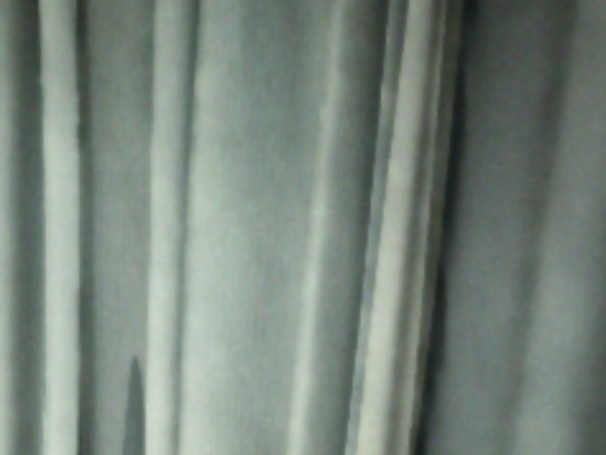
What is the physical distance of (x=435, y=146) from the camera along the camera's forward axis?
5.863ft

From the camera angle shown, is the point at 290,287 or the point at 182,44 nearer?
the point at 182,44

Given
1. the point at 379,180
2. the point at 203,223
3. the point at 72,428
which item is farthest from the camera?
the point at 72,428

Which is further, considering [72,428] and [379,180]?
[72,428]

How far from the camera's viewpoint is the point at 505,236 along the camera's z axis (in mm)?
1838

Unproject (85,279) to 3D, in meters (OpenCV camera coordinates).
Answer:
(-0.315, 0.076, 2.199)

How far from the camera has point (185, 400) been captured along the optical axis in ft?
6.709

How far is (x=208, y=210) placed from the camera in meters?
1.924

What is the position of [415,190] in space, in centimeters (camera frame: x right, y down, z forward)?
(12.8, -4.2, 175.1)

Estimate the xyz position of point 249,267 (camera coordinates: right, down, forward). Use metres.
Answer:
(-0.069, 0.051, 1.956)

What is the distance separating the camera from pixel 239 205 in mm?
1919

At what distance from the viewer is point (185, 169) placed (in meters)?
1.926

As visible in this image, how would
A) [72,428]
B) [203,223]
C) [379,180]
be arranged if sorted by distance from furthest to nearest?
[72,428] → [203,223] → [379,180]

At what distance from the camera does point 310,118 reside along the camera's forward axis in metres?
1.890

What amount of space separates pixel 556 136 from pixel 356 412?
1.426ft

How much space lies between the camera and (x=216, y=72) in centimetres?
184.7

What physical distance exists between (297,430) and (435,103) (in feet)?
1.485

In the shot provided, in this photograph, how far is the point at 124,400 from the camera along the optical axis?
7.574 feet

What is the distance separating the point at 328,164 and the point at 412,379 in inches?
12.08

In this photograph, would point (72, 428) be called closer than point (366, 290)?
No

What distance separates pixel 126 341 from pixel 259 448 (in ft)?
1.004

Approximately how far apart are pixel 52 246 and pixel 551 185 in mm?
780

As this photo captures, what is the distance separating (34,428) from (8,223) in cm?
38.3
